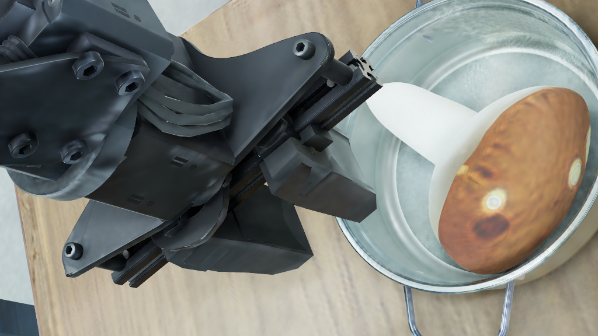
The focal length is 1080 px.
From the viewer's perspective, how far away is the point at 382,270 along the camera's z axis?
348 mm

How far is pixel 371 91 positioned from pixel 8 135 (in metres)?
0.108

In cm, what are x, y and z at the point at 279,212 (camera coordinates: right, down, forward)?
(-0.6, 1.4, 34.5)

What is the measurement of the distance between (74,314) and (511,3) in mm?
232

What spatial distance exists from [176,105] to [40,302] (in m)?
0.243

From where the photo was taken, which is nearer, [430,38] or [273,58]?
[273,58]

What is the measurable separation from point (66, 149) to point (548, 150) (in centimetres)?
15.0

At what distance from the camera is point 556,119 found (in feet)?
1.056

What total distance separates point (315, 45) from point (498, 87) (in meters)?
0.118

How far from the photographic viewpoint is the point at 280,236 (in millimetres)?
335

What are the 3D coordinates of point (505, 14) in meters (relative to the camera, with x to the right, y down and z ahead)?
(0.068, -0.051, 0.358)

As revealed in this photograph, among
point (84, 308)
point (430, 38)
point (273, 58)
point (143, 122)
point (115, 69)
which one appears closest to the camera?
point (115, 69)

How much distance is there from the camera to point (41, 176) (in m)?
0.250

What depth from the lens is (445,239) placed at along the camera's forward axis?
0.332 metres

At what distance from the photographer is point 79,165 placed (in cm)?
25.0

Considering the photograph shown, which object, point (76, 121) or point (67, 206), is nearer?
point (76, 121)

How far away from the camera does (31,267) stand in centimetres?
48.6

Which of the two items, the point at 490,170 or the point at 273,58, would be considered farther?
the point at 490,170

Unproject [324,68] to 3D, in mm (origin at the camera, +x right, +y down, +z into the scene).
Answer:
(7, -26, 278)

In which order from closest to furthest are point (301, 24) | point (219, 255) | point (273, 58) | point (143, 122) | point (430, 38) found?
point (143, 122), point (273, 58), point (219, 255), point (430, 38), point (301, 24)

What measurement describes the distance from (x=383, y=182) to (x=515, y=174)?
80 mm

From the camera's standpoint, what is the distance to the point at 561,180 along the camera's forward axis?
325 mm

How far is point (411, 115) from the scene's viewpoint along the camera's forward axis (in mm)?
354
